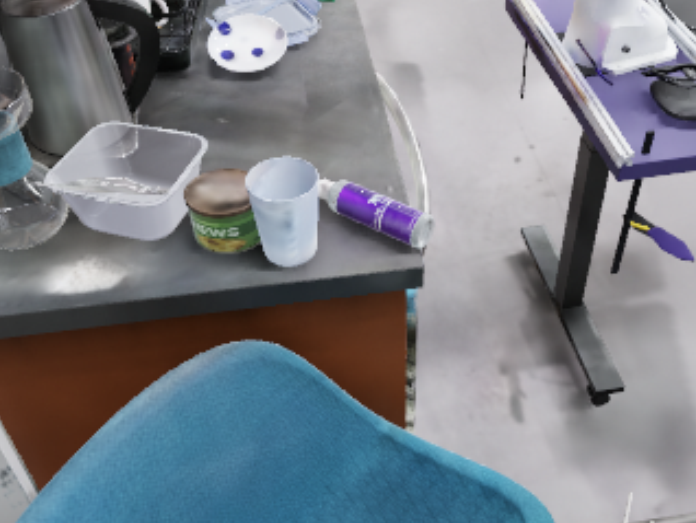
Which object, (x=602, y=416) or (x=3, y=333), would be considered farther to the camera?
(x=602, y=416)

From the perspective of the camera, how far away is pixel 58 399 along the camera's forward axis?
46.93 inches

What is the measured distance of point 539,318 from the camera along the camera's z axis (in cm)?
215.4

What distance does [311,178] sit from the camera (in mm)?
1057

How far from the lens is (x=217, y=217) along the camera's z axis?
1059 millimetres

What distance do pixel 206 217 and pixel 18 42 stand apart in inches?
14.57

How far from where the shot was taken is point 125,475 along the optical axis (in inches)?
39.37

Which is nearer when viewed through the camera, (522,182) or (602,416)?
(602,416)

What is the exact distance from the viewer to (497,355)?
2071 millimetres

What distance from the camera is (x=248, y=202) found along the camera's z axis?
1.07 meters

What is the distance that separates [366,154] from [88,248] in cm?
42.3

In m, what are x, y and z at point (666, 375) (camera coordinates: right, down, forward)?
(0.782, 0.280, 1.998)

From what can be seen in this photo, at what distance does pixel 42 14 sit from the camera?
1.13 meters

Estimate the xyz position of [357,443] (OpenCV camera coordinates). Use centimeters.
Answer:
(1.5, 25.7, 117.9)

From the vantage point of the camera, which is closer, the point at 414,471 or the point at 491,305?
the point at 414,471

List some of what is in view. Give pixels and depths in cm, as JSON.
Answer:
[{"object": "purple pump bottle", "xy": [388, 219], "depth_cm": 109.0}, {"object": "white plate", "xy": [241, 38], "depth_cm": 148.3}, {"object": "translucent cup", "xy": [270, 189], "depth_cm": 108.3}, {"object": "silver electric kettle", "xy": [75, 86], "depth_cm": 119.0}]

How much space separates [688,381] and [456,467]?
102.0 cm

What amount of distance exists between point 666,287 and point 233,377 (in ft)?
5.03
